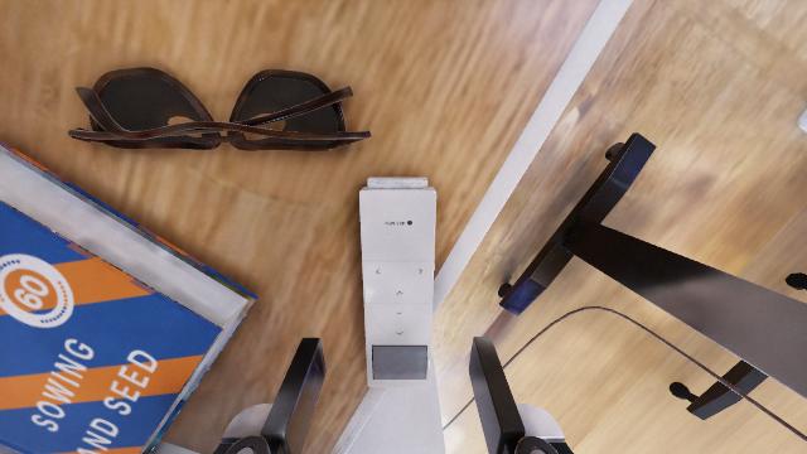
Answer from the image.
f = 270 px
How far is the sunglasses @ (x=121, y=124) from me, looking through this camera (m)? 0.146 metres
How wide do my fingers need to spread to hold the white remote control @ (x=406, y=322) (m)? 0.040 metres
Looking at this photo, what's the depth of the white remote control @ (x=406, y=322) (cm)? 16.5 centimetres
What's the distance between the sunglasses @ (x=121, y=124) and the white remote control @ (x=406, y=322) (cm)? 19.0 centimetres
